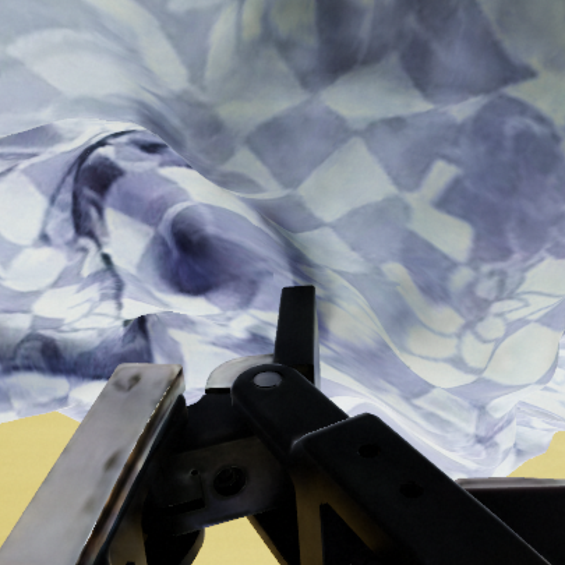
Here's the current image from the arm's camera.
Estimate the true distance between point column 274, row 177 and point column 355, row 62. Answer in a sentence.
Measured point to point, point column 274, row 177 and point column 355, row 62 are 23mm apart.
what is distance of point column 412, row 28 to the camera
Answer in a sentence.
Relative to the camera, point column 412, row 28 sits at a depth of 110mm.
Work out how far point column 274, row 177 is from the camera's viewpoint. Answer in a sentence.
The z-distance from the camera to point column 274, row 177 is 123mm.
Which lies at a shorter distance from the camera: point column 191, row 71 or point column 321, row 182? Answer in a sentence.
The nearer to the camera, of point column 191, row 71 and point column 321, row 182, is point column 191, row 71.
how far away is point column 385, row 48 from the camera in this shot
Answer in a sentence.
In this image, the depth of point column 385, row 48 is roughly 111mm.
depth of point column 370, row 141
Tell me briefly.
The camera is separated from point column 370, row 141 by 125mm.
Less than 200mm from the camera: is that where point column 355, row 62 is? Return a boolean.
True
